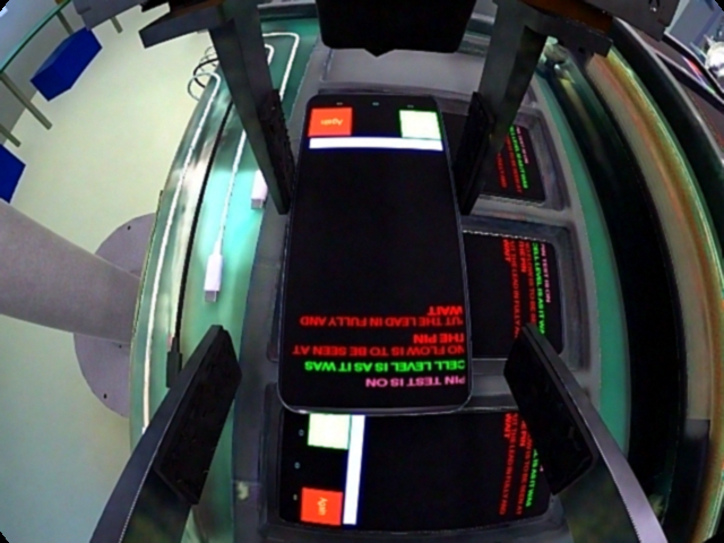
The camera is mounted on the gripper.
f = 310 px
1. Not the pixel distance, the real one: how far is the white cable plug at 215,275 from the spot at 630,410?
30.1 centimeters
2. From this vantage point, how far off is the black cable at 204,187?
19.5 centimeters
3. how far away is the white cable plug at 215,275 from the camera in this shot
17.2 centimeters
4. I want to know how far the spot at 50,269 is from the camera.
28.3 centimeters
5. Depth estimate for the spot at 424,264, please.
11.9 centimeters
6. How much further from the lens than the spot at 405,318 is the spot at 630,410?
3.3 centimeters
